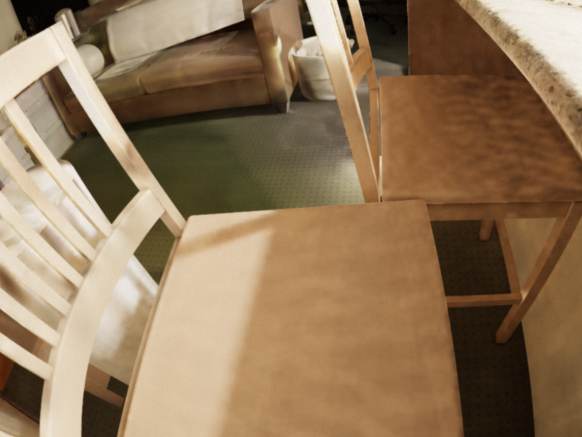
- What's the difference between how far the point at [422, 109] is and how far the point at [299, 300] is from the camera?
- It's 256 mm farther away.
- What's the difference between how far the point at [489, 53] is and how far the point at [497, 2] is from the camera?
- It's 492 mm farther away.
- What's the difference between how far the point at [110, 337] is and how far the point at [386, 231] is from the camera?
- It's 124 mm farther away.
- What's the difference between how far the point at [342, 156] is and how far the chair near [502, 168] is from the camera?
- It's 1183 mm farther away.
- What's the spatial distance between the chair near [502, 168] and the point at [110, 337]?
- roughly 837 mm
